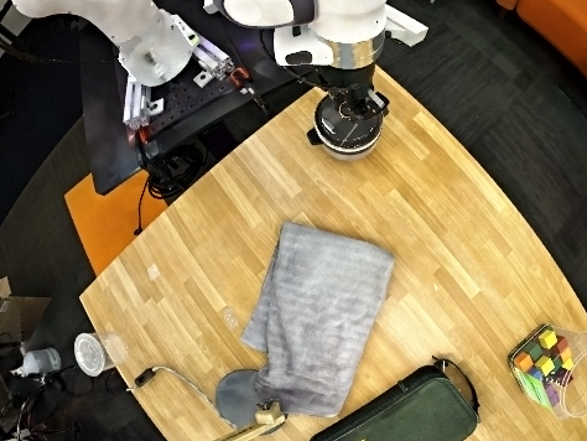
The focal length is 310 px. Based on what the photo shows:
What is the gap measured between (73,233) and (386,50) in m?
2.079

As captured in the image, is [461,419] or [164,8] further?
[164,8]

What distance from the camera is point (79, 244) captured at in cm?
152.7

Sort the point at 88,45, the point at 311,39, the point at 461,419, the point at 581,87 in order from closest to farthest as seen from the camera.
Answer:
the point at 311,39 < the point at 461,419 < the point at 88,45 < the point at 581,87

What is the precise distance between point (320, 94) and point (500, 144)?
1140mm

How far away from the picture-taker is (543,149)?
1192mm

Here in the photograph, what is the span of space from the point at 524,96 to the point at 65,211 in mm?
2787

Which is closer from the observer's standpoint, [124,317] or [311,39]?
[311,39]

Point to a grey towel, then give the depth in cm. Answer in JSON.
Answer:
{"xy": [346, 281], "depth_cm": 53.8}

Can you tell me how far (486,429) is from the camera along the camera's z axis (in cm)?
44.6

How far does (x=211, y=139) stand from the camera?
2.625 ft

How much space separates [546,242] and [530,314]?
982mm

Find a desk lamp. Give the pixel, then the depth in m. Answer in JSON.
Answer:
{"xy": [240, 405], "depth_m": 0.528}

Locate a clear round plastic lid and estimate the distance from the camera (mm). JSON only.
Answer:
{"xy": [88, 364], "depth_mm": 492}

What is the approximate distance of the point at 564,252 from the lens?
43.20 inches

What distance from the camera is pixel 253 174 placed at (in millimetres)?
612

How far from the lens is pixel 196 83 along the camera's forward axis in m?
0.614

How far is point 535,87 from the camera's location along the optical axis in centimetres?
124.4

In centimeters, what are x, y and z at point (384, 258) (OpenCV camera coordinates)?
(15.7, 6.6, 51.8)

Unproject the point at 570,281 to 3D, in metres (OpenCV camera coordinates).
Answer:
(1.349, 0.318, 1.066)
